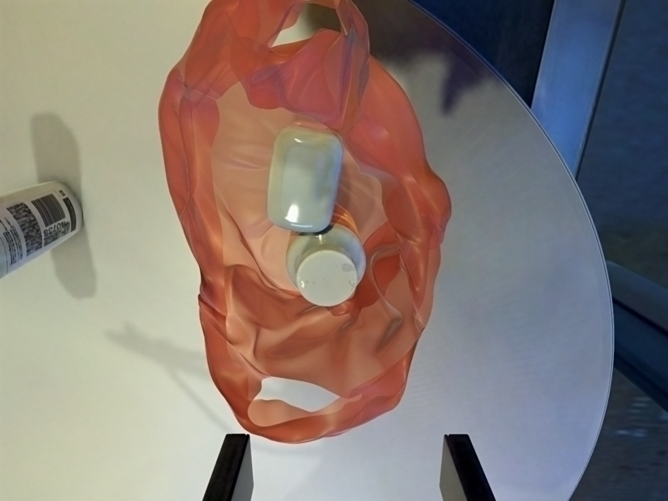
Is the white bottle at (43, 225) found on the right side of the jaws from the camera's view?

no

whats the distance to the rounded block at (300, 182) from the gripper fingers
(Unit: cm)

approx. 14.9 cm

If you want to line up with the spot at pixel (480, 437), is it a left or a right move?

right

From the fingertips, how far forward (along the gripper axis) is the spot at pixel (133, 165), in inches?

approx. 8.8 in

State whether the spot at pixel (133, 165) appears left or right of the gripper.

left

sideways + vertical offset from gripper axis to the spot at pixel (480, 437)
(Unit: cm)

15.4 cm right / 22.5 cm down

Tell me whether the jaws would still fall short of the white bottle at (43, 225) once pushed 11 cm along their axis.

yes

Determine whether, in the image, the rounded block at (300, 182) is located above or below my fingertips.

above

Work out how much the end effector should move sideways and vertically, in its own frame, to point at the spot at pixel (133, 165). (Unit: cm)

16.3 cm left / 6.6 cm up

